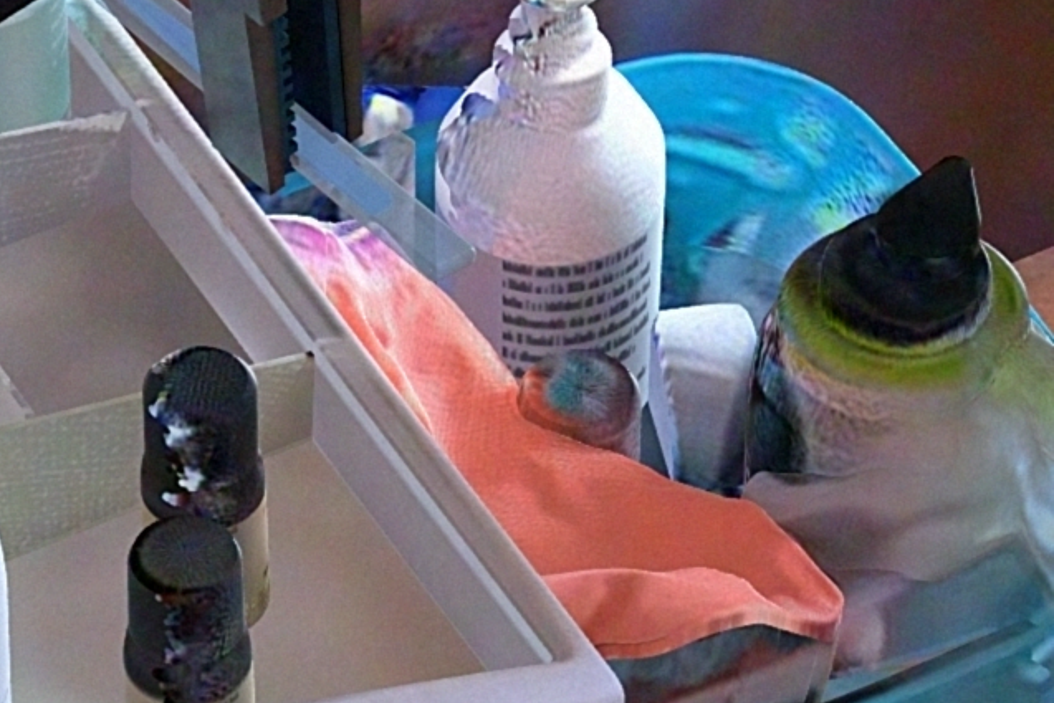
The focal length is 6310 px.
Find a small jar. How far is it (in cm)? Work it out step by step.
Position in the image: (598, 381)
Edge pixels: (524, 374), (640, 414)
Size in pixels = √((640 - 524)² + (414 - 374)²) = 123 px
Physical size ≈ 2.6 cm
Distance = focal length × physical size / size in pixels = 6310 × 2.6 / 123 = 133.4 cm
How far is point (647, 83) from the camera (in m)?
1.43
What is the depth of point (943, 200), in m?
1.30
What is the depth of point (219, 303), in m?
1.23
